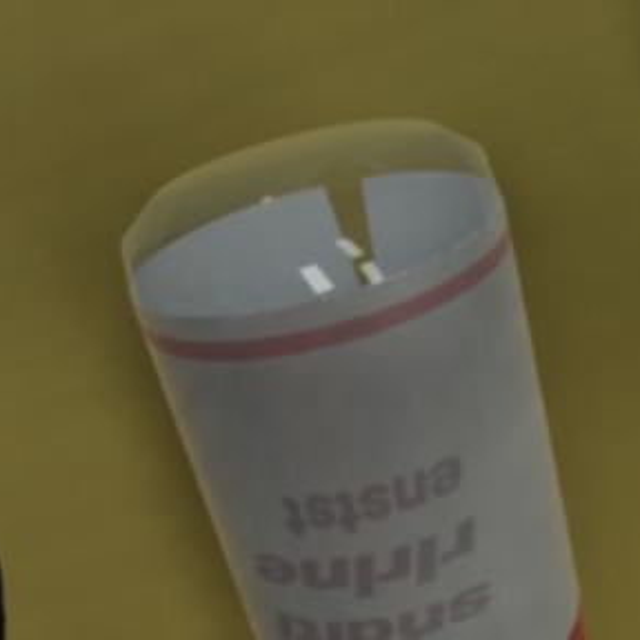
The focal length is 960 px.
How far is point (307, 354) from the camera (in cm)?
12.7
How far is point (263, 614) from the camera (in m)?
0.155
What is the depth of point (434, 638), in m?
0.147
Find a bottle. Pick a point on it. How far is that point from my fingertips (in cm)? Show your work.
Where the fingertips would meet: at (421, 552), depth ≈ 9.7 cm
Bottle: at (385, 474), depth ≈ 13.5 cm
Ahead = object depth - fingertip depth = 13.5 - 9.7 = 3.8 cm
Right of the fingertips ≈ -0.5 cm
Down from the fingertips ≈ -0.2 cm
Total distance = √(ahead² + right² + down²) = √(3.8² + (-0.5)² + (-0.2)²) = 3.8 cm
